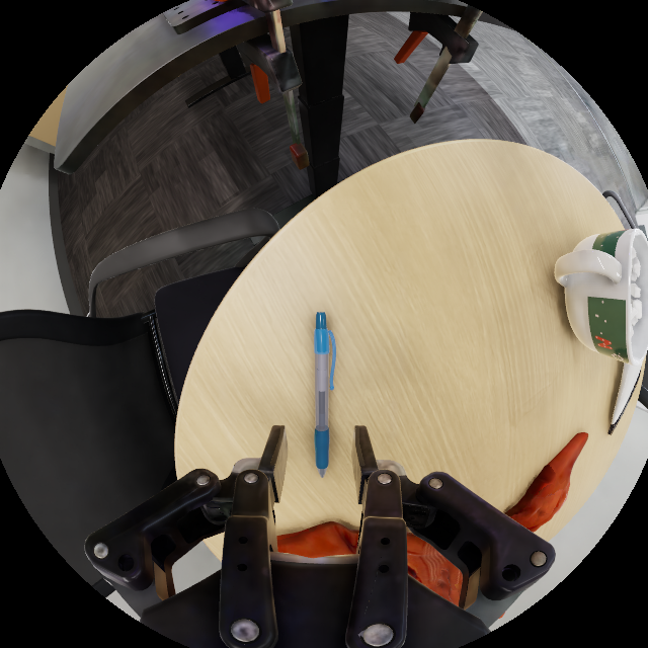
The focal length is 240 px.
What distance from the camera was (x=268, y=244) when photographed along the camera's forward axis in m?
0.15

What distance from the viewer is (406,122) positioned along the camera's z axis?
0.74 meters

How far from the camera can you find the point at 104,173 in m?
0.75

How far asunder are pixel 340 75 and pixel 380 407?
1.530 feet

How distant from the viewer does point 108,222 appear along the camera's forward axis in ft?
2.60

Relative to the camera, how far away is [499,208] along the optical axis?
0.484 feet

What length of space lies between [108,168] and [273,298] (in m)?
1.54

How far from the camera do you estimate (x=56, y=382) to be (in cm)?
18.5

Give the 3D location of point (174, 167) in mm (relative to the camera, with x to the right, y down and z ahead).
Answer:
(-659, -691, 766)

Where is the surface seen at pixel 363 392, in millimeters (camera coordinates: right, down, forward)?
(29, 49, 168)

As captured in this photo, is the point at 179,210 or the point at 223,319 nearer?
the point at 223,319

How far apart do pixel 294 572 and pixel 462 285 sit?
18.6cm

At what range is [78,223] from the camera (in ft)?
2.57

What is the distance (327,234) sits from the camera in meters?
0.15

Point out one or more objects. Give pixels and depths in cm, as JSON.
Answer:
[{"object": "orange-red cloth", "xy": [524, 505], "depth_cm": 17.2}, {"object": "blue pen", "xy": [322, 456], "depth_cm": 16.5}]

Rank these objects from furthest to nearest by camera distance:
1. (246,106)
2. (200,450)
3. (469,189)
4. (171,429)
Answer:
(246,106) → (171,429) → (200,450) → (469,189)

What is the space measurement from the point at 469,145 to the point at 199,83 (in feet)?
4.78

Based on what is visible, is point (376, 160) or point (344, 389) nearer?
point (344, 389)
